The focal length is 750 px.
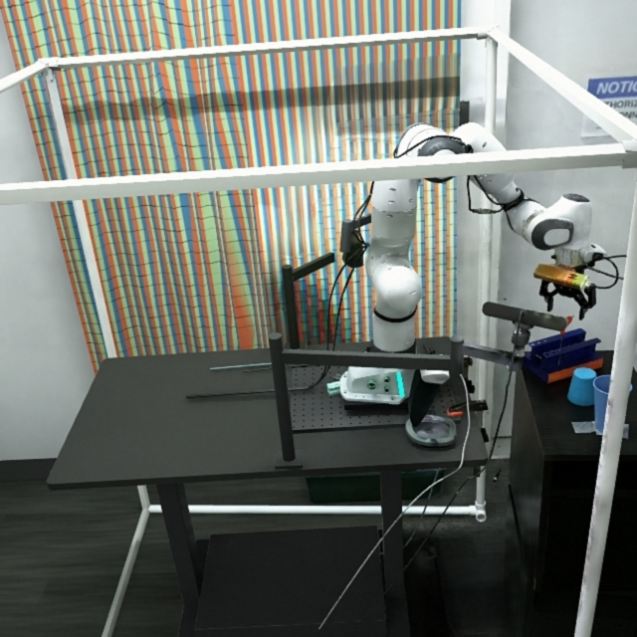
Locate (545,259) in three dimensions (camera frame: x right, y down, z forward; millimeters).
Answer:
(921, -240, 3023)

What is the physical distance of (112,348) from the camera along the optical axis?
282.5 cm

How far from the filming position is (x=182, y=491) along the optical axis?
230.3cm

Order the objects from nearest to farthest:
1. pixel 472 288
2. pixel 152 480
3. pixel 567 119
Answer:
pixel 152 480 → pixel 567 119 → pixel 472 288

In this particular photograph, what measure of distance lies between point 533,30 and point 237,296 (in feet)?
4.718

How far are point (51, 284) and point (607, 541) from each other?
2.220 meters

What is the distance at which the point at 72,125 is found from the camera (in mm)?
2596

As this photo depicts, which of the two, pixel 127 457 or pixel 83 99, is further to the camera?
pixel 83 99

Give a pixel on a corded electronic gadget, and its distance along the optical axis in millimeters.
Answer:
(415,426), 1938 millimeters

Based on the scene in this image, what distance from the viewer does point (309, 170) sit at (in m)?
1.108

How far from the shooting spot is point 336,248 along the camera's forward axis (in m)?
2.787

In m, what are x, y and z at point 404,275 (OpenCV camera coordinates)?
(0.208, -0.105, 1.805)

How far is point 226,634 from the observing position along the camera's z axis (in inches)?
90.66

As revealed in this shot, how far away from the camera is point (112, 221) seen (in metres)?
2.764

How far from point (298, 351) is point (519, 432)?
0.894 m

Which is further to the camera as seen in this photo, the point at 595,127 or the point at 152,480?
the point at 595,127

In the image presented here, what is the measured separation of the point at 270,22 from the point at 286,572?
5.907ft

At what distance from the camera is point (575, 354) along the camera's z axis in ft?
7.100
